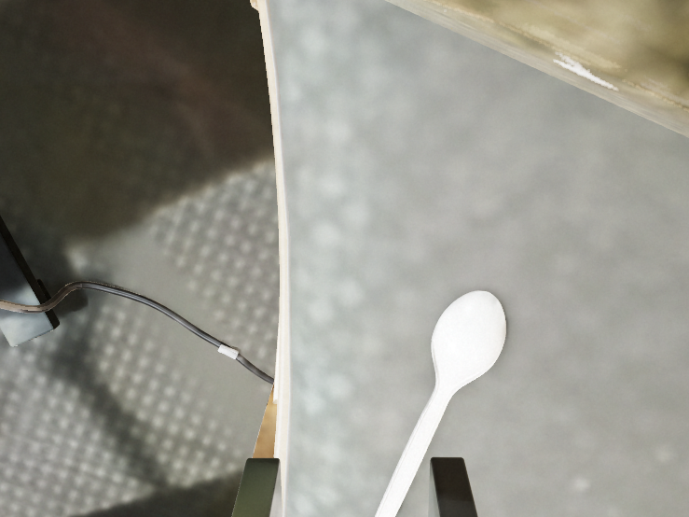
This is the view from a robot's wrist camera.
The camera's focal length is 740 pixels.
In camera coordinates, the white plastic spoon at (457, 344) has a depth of 37.9 cm.
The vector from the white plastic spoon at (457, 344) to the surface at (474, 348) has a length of 0.9 cm.
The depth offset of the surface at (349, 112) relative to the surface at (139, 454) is -72.4 cm.
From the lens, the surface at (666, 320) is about 38.7 cm away.
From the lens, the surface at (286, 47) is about 38.6 cm away.
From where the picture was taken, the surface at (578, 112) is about 37.5 cm away.
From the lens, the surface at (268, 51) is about 42.2 cm away.
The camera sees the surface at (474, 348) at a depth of 37.8 cm.
